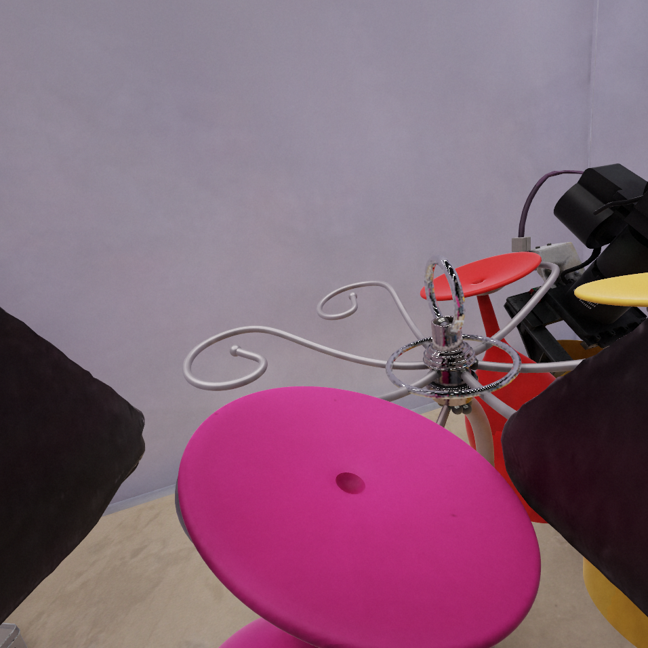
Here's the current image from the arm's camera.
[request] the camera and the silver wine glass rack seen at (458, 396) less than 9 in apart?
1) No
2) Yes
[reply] 2
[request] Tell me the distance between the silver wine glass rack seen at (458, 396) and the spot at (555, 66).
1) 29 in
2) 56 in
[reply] 1
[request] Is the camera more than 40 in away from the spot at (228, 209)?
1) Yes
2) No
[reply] 2
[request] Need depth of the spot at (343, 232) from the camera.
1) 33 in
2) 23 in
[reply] 2
